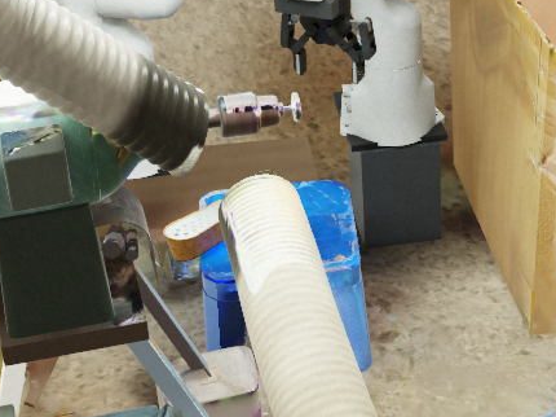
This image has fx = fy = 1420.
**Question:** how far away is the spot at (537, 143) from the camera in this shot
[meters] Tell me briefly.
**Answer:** Roughly 2.16 m.

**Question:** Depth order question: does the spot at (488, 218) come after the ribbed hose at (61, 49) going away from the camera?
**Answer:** yes

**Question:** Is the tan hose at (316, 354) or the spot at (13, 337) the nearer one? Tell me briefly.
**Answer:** Going with the tan hose at (316, 354).

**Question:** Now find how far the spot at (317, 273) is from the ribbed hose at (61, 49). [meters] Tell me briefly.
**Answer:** Around 0.39 m, point to point.

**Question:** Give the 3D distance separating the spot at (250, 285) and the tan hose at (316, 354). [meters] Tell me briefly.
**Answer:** 0.15 m or so.

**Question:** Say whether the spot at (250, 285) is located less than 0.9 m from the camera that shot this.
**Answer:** no

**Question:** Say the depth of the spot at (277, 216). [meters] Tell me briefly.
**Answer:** Estimated at 1.72 m.

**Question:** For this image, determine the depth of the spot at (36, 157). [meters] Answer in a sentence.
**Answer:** It's about 1.65 m away.

